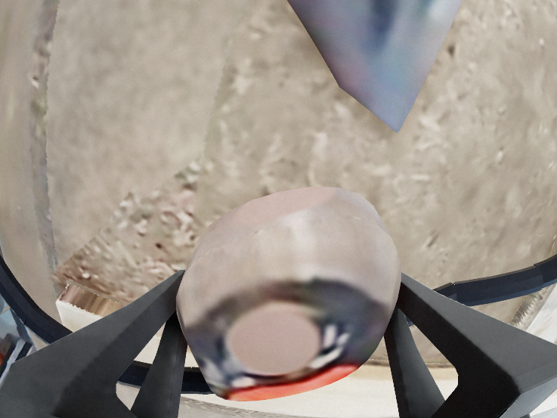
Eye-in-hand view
Q1. How far from the camera would you say the black hose at x=465, y=295 is?
(A) 282 mm (B) 132 mm
A1. (B) 132 mm

Q2. Is it more than 120 mm from the camera to point x=141, y=304?
(A) No (B) Yes
A2. (A) No

Q3. From this vantage point, how far off is point x=255, y=342?
(A) 86 mm (B) 162 mm
A3. (A) 86 mm

Q4. Which of point x=301, y=363 or point x=49, y=363 is the shorter distance from the camera?
(A) point x=301, y=363 (B) point x=49, y=363
A4. (B) point x=49, y=363

Q5. What distance separates point x=277, y=281 from the camera?
(A) 222 mm (B) 129 mm (C) 75 mm (D) 380 mm
A5. (C) 75 mm

Q6. how far is the black hose at x=465, y=295 from point x=134, y=370 in real life
(A) 754 mm (B) 174 mm (C) 362 mm (D) 84 mm
A6. (B) 174 mm

